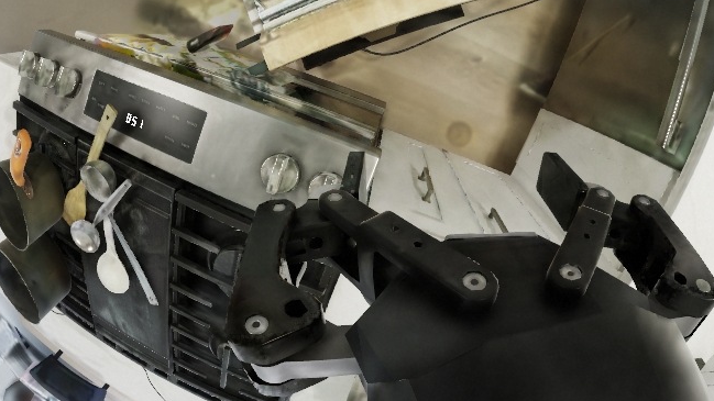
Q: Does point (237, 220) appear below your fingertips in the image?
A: Yes.
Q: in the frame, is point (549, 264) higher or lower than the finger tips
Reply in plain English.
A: In the frame, point (549, 264) appears lower than the finger tips.
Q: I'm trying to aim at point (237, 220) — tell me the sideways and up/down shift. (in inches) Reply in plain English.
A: You'd go 9.3 in left and 7.6 in down.
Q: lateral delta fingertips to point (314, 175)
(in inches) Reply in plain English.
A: Maybe 5.1 in left.
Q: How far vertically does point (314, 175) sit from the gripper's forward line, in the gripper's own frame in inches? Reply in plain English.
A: I'd say 5.7 in down.
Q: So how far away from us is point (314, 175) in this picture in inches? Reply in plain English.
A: Its depth is about 18.1 in.
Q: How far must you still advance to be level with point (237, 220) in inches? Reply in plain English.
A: Approx. 8.1 in.
